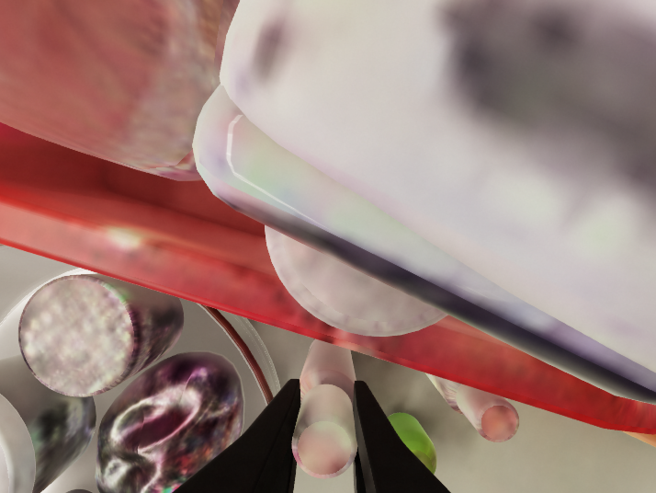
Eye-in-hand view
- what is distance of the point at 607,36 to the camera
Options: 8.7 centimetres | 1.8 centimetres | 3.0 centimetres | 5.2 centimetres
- 3.0 centimetres
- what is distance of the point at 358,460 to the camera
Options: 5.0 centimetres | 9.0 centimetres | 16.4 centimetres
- 9.0 centimetres
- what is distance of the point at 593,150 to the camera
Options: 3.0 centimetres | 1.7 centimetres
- 3.0 centimetres
